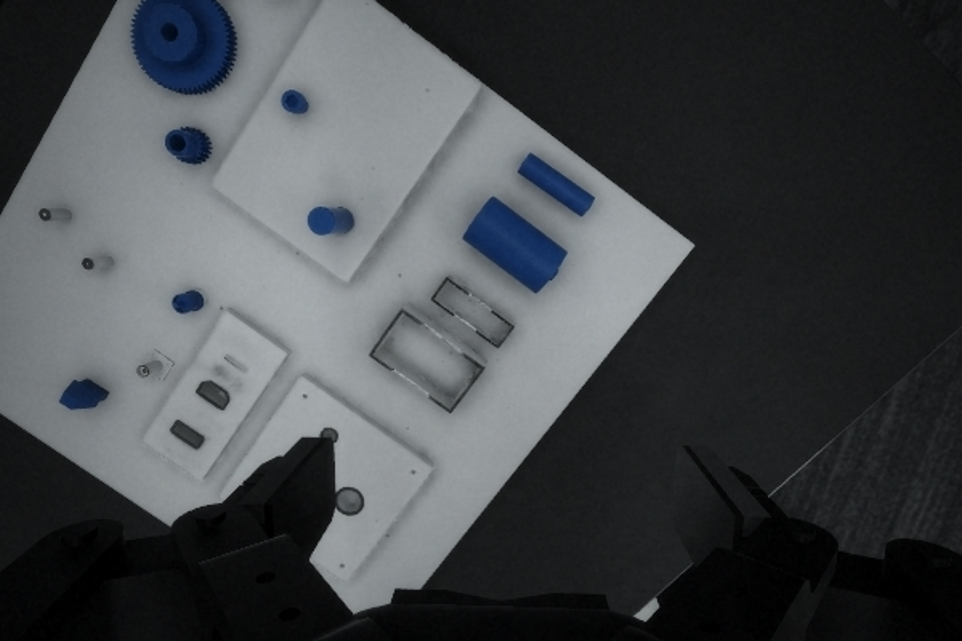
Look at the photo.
What horizontal-and-vertical displacement aligns the gripper with the blue short cylinder at pixel (337, 218)? (in centimeters) 9.9cm to the left, 6.4cm up
how far to strafe and how far to raise or lower to aim at the large blue cylinder at pixel (529, 258)
(in centimeters) 1.3cm to the right, 4.1cm up
To reach the thin blue rod, how far do I go left or right, up or down, forward or back? (in centimeters) 3.1cm to the right, 8.5cm up, 22.1cm forward
For the fingers to point straight at the small blue gear at pixel (178, 145), how much horizontal and vertical travel is needed? (in centimeters) 20.8cm to the left, 11.0cm up
